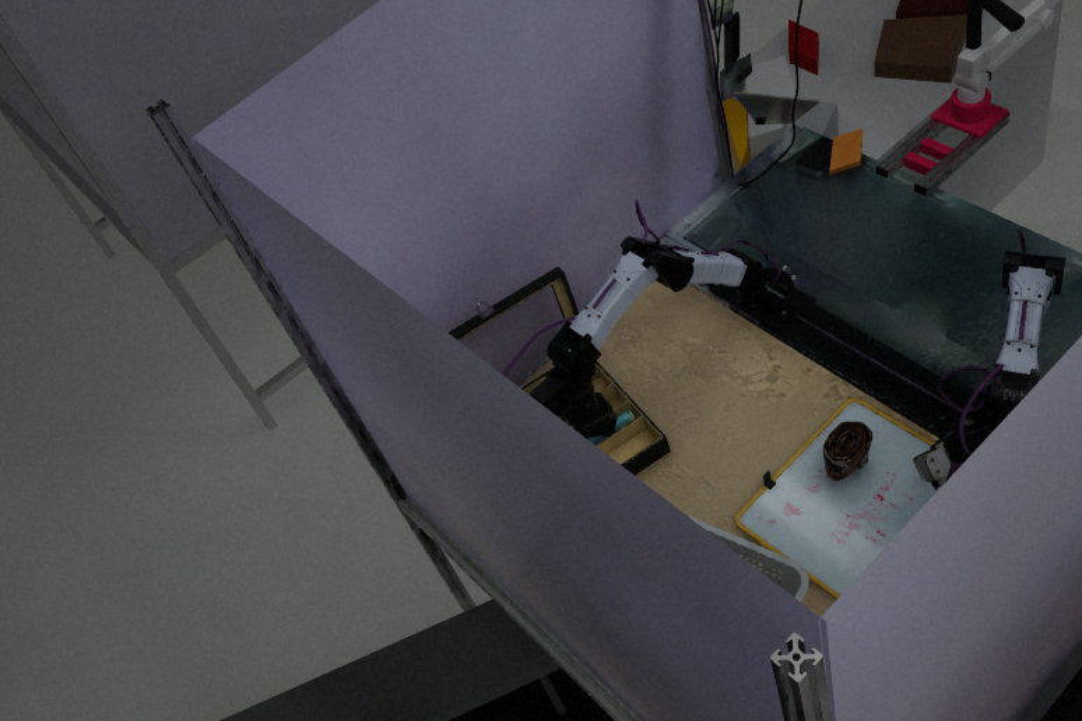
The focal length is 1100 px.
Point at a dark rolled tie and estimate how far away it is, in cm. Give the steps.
Position in the image: (846, 447)
Edge pixels: (847, 422), (847, 476)
Size in the image = 476 - 422 = 54 px
Real size: about 9.8 cm
Distance = focal length * real size / size in the image = 1100 * 9.8 / 54 = 199.6 cm
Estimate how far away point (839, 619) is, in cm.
92.8
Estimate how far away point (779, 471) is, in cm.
205.7
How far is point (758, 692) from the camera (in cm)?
117.8
